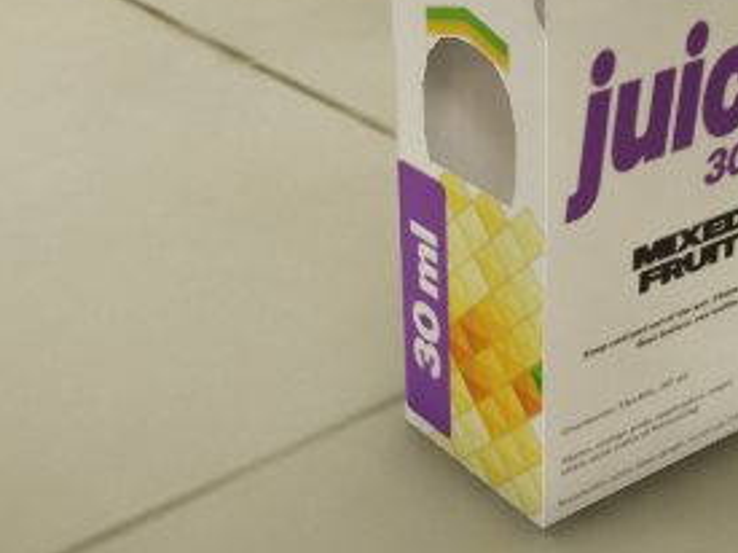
Query: In this image, which is closer: the point at (468, 250) or the point at (395, 210)?
A: the point at (468, 250) B: the point at (395, 210)
Result: A
Query: In this image, which is closer: the point at (210, 232) or the point at (723, 350)?
A: the point at (723, 350) B: the point at (210, 232)
Result: A
Query: In this image, which is closer: the point at (296, 170) or the point at (151, 353)?
A: the point at (151, 353) B: the point at (296, 170)
Result: A
Query: Camera distance of the point at (103, 181)?
A: 63.0 centimetres B: 26.4 centimetres C: 40.8 centimetres D: 17.0 centimetres
Result: C
Query: Say how far the point at (296, 170) is from the point at (468, 250).
A: 30.6 centimetres B: 14.3 centimetres
Result: B
